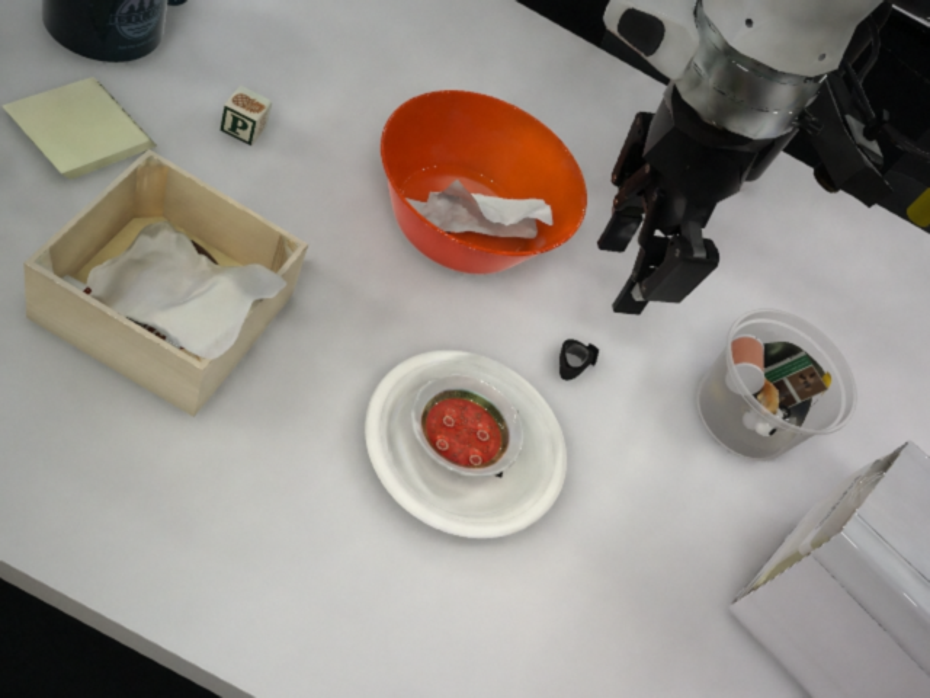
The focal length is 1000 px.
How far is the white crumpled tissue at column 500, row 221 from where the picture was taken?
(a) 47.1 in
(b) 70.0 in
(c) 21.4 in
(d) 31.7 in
(d)
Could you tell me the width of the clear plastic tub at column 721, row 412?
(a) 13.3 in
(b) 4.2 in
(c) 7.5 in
(b)
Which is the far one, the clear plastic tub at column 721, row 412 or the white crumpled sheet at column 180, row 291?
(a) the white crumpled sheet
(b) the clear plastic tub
(b)
